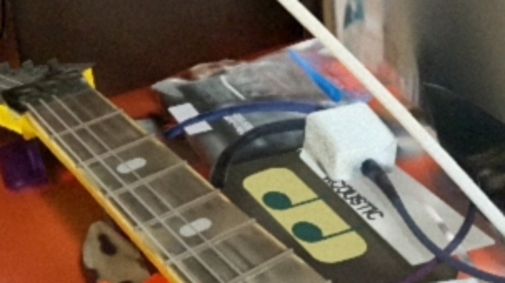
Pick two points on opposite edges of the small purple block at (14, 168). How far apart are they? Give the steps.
True size: about 2.6 cm
Endpoints: (0, 173), (41, 161)
Size in the image = sqrt((41 - 0)^2 + (173 - 161)^2) = 43 px
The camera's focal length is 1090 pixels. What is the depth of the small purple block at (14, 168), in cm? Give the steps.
Depth = focal length * true size / size in the image = 1090 * 2.6 / 43 = 65.9 cm
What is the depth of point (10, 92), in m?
0.59
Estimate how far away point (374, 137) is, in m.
0.58
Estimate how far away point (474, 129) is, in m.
0.59
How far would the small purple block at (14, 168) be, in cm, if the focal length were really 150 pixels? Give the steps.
Depth = focal length * true size / size in the image = 150 * 2.6 / 43 = 9.1 cm
